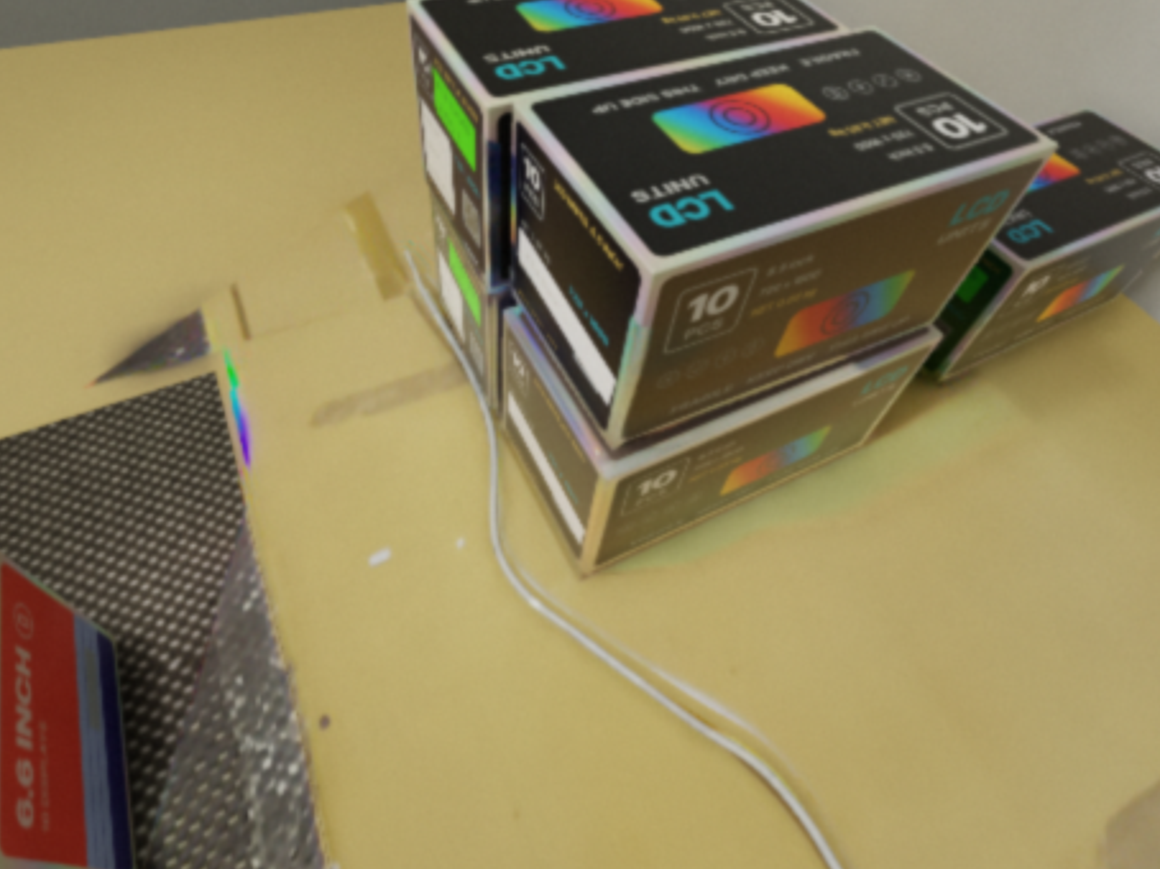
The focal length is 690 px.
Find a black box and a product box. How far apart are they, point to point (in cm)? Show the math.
Black box: pixel (864, 215), depth ~ 22.6 cm
Product box: pixel (688, 476), depth ~ 30.4 cm
Difference in the image plane ~ 10.4 cm
Depth difference = 30.4 - 22.6 = 7.8 cm
Total distance = sqrt(difference in the image plane**2 + depth difference**2) = sqrt(10.4**2 + 7.8**2) = 13.0 cm
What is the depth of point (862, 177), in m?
0.232
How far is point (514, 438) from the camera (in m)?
0.373
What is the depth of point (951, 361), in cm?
40.9
